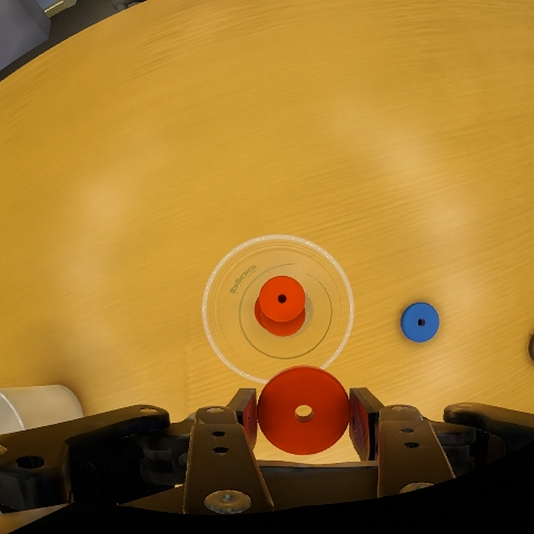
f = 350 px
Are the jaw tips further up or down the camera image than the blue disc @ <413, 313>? In the camera image, the jaw tips appear further down.
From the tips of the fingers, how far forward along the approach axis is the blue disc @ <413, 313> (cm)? Around 17.0 cm to go.
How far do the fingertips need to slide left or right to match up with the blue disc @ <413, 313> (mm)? Approximately 108 mm to the right.
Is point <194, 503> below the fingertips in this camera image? Yes.
